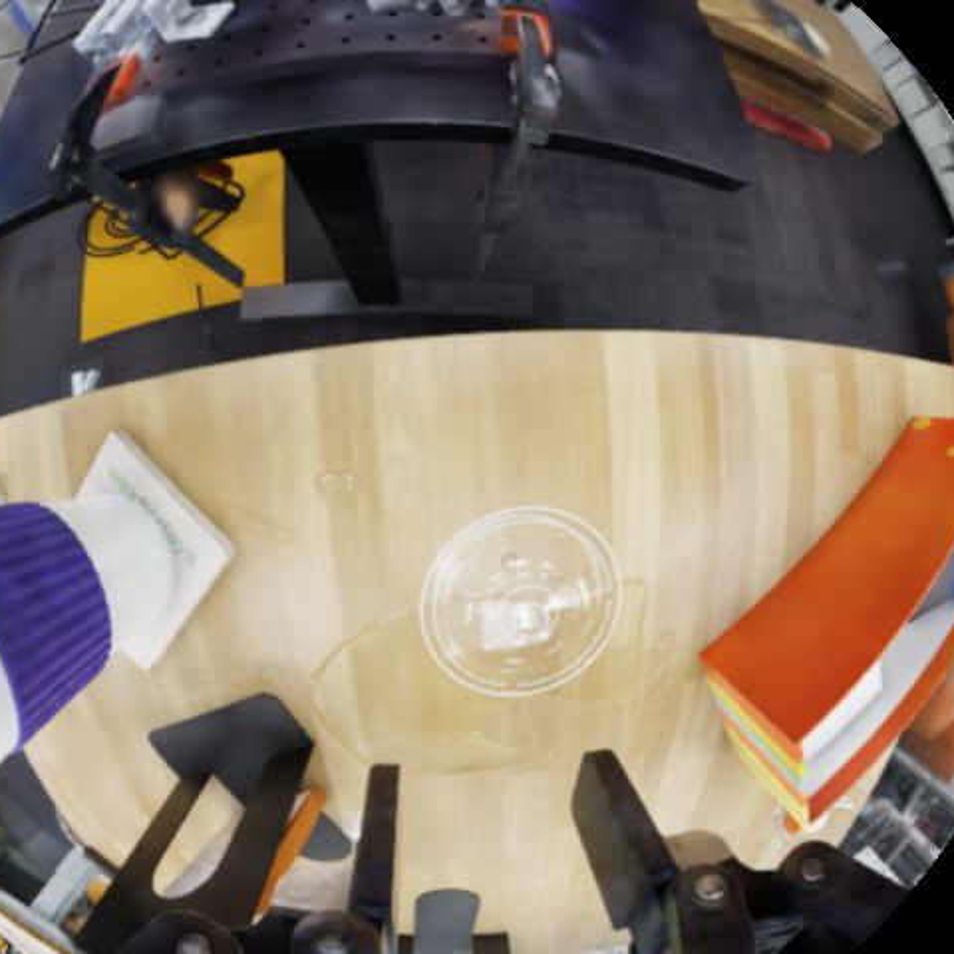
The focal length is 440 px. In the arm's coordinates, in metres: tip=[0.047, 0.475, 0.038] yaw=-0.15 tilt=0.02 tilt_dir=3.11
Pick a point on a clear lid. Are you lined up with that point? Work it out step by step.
Clear lid: at (509, 575)
Going straight down, the gripper lands at: (461, 605)
Offset right in the picture ≈ 0.020 m
Offset up in the picture ≈ 0.015 m
Picture right, in the arm's axes = (cos(yaw), sin(yaw)) = (cos(-0.15), sin(-0.15)) = (0.989, -0.149)
Picture up, in the arm's axes = (-sin(yaw), cos(yaw)) = (0.149, 0.989)
Move = offset right × picture right + offset up × picture up = 0.020 × (0.989, -0.149) + 0.015 × (0.149, 0.989) = (0.022, 0.012) m
Target = tip + move = (0.047, 0.475) + (0.022, 0.012) = (0.069, 0.487) m
Length of the move = √(0.022² + 0.012²) = 0.025 m
Lined up (within 0.02 m)? 0.025 ≥ 0.02, so no
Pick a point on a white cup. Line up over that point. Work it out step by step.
White cup: at (30, 623)
Going straight down, the gripper lands at: (461, 605)
Offset right in the picture ≈ -0.133 m
Offset up in the picture ≈ 0.023 m, ignoring height (the point only appears below the landing spot because of the viewpoint)
Picture right, in the arm's axes = (cos(yaw), sin(yaw)) = (cos(-0.15), sin(-0.15)) = (0.989, -0.149)
Picture up, in the arm's axes = (-sin(yaw), cos(yaw)) = (0.149, 0.989)
Move = offset right × picture right + offset up × picture up = -0.133 × (0.989, -0.149) + 0.023 × (0.149, 0.989) = (-0.128, 0.043) m
Target = tip + move = (0.047, 0.475) + (-0.128, 0.043) = (-0.081, 0.518) m
Length of the move = √((-0.128)² + 0.043²) = 0.135 m
Lined up before the move (within 0.02 m)? 0.135 ≥ 0.02, so no
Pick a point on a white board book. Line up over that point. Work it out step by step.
White board book: at (167, 503)
Going straight down, the gripper lands at: (461, 605)
Offset right in the picture ≈ -0.139 m
Offset up in the picture ≈ 0.044 m
Picture right, in the arm's axes = (cos(yaw), sin(yaw)) = (cos(-0.15), sin(-0.15)) = (0.989, -0.149)
Picture up, in the arm's axes = (-sin(yaw), cos(yaw)) = (0.149, 0.989)
Move = offset right × picture right + offset up × picture up = -0.139 × (0.989, -0.149) + 0.044 × (0.149, 0.989) = (-0.131, 0.064) m
Target = tip + move = (0.047, 0.475) + (-0.131, 0.064) = (-0.084, 0.539) m
Length of the move = √((-0.131)² + 0.064²) = 0.146 m
Lined up before the move (within 0.02 m)? 0.146 ≥ 0.02, so no
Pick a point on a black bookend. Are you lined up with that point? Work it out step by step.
Black bookend: at (253, 750)
Going straight down, the gripper lands at: (461, 605)
Offset right in the picture ≈ -0.117 m
Offset up in the picture ≈ -0.108 m
Picture right, in the arm's axes = (cos(yaw), sin(yaw)) = (cos(-0.15), sin(-0.15)) = (0.989, -0.149)
Picture up, in the arm's axes = (-sin(yaw), cos(yaw)) = (0.149, 0.989)
Move = offset right × picture right + offset up × picture up = -0.117 × (0.989, -0.149) + (-0.108) × (0.149, 0.989) = (-0.132, -0.089) m
Target = tip + move = (0.047, 0.475) + (-0.132, -0.089) = (-0.085, 0.386) m
Length of the move = √((-0.132)² + (-0.089)²) = 0.159 m
Lined up (within 0.02 m)? 0.159 ≥ 0.02, so no
